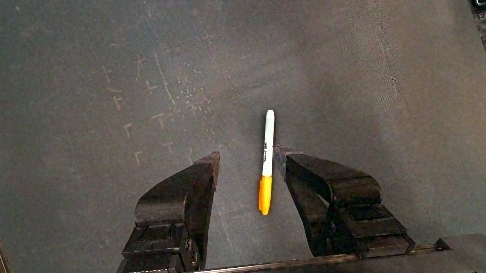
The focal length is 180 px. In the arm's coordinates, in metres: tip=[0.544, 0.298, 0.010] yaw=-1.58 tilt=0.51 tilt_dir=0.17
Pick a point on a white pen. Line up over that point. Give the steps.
White pen: pixel (266, 166)
Going straight down, the gripper lands at: (249, 142)
Gap right in the image ≈ 0.020 m
Gap up in the image ≈ -0.032 m
Image right, in the arm's axes = (cos(yaw), sin(yaw)) = (cos(-1.58), sin(-1.58)) = (-0.009, -1.000)
Image up, in the arm's axes = (-sin(yaw), cos(yaw)) = (1.000, -0.009)
Move = gap right × image right + gap up × image up = 0.020 × (-0.009, -1.000) + (-0.032) × (1.000, -0.009) = (-0.032, -0.020) m
New position = tip + move = (0.544, 0.298) + (-0.032, -0.020) = (0.512, 0.278) m
Distance to move = √((-0.032)² + (-0.020)²) = 0.038 m
Lined up before the move (within 0.02 m)? 0.038 ≥ 0.02, so no
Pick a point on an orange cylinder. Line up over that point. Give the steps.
Orange cylinder: pixel (265, 183)
Going straight down, the gripper lands at: (249, 142)
Gap right in the image ≈ 0.017 m
Gap up in the image ≈ -0.054 m
Image right, in the arm's axes = (cos(yaw), sin(yaw)) = (cos(-1.58), sin(-1.58)) = (-0.009, -1.000)
Image up, in the arm's axes = (-sin(yaw), cos(yaw)) = (1.000, -0.009)
Move = gap right × image right + gap up × image up = 0.017 × (-0.009, -1.000) + (-0.054) × (1.000, -0.009) = (-0.054, -0.017) m
New position = tip + move = (0.544, 0.298) + (-0.054, -0.017) = (0.490, 0.281) m
Distance to move = √((-0.054)² + (-0.017)²) = 0.057 m
Lined up before the move (within 0.02 m)? 0.057 ≥ 0.02, so no
